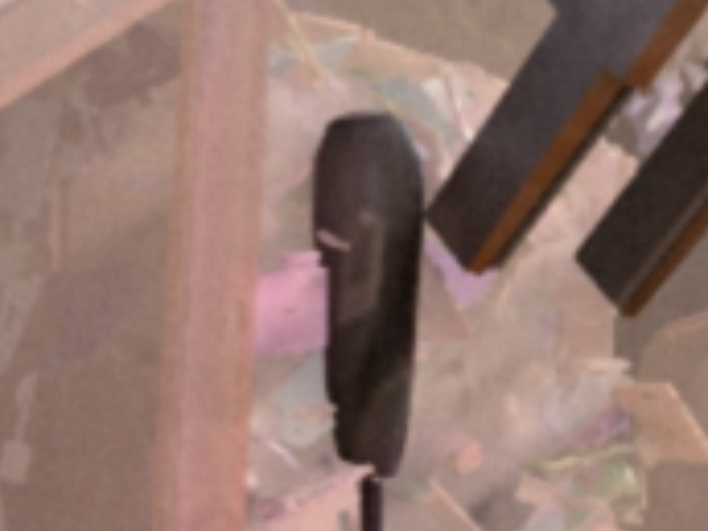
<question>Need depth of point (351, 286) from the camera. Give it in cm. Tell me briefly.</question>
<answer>Point (351, 286) sits about 42.8 cm away.</answer>
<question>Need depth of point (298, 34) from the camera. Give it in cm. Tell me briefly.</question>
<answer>Point (298, 34) sits about 43.0 cm away.</answer>
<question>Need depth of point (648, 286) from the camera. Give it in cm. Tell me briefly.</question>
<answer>Point (648, 286) sits about 41.9 cm away.</answer>
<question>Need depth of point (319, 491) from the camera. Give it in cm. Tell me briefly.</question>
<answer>Point (319, 491) sits about 42.5 cm away.</answer>
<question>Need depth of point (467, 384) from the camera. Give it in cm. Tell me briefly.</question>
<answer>Point (467, 384) sits about 46.1 cm away.</answer>
